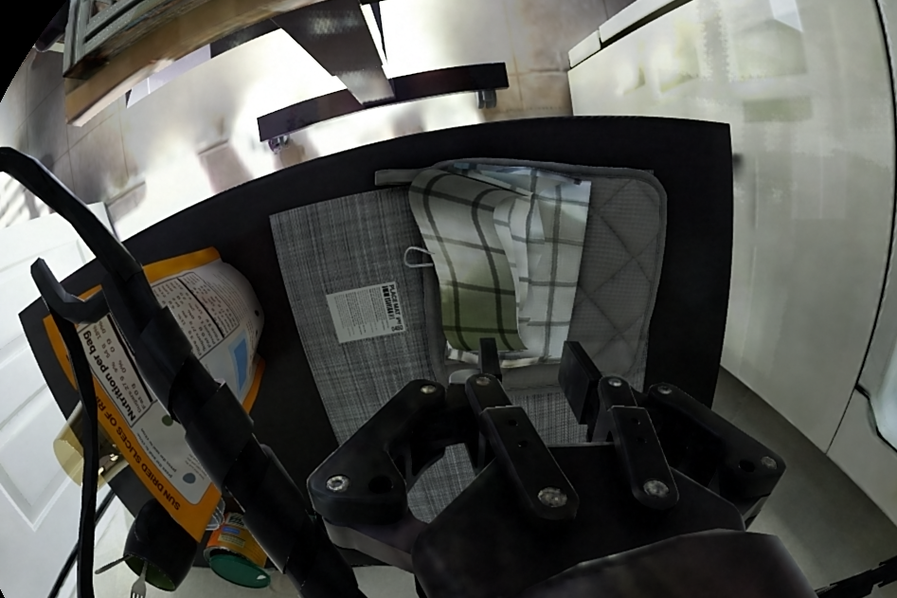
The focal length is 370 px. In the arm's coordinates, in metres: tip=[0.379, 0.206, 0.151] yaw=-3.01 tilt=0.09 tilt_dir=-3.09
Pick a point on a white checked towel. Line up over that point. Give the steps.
White checked towel: pixel (501, 262)
Going straight down, the gripper lands at: (484, 282)
Error right in the picture ≈ 0.011 m
Error up in the picture ≈ 0.016 m
Picture right, in the arm's axes = (cos(yaw), sin(yaw)) = (cos(-3.01), sin(-3.01)) = (-0.991, -0.131)
Picture up, in the arm's axes = (-sin(yaw), cos(yaw)) = (0.131, -0.991)
Move = error right × picture right + error up × picture up = 0.011 × (-0.991, -0.131) + 0.016 × (0.131, -0.991) = (-0.009, -0.017) m
Goal = tip + move = (0.379, 0.206) + (-0.009, -0.017) = (0.370, 0.189) m
Distance to move = √((-0.009)² + (-0.017)²) = 0.019 m
Lined up before the move (within 0.02 m)? 0.019 < 0.02, so yes
